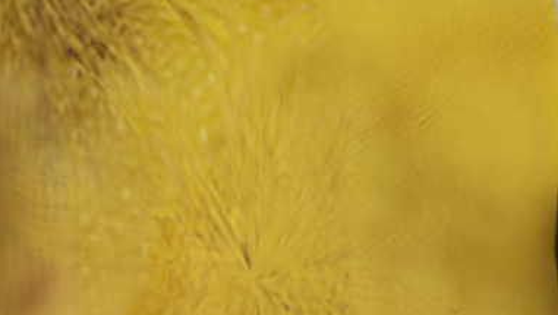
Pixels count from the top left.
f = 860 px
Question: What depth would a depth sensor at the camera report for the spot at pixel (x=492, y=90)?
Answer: 0.098 m

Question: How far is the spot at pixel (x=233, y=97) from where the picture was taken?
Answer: 0.098 m

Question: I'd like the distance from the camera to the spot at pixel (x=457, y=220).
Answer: 0.091 m

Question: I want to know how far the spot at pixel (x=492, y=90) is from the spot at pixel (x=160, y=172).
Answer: 0.039 m

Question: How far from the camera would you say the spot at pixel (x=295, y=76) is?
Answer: 0.099 m

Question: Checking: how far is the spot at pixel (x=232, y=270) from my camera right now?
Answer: 0.089 m

